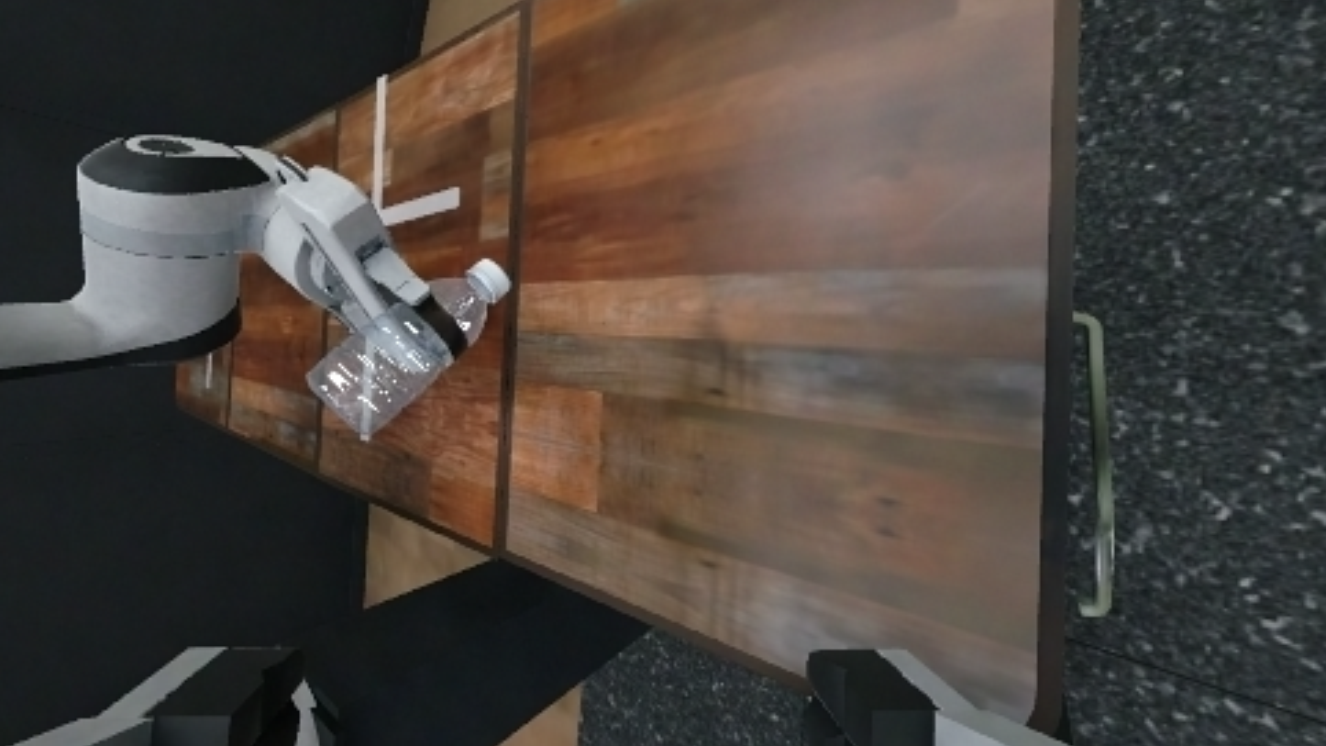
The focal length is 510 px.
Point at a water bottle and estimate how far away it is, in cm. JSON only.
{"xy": [455, 320], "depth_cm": 37.0}
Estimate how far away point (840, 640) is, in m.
0.329
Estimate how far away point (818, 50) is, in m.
0.354
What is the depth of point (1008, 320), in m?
0.283
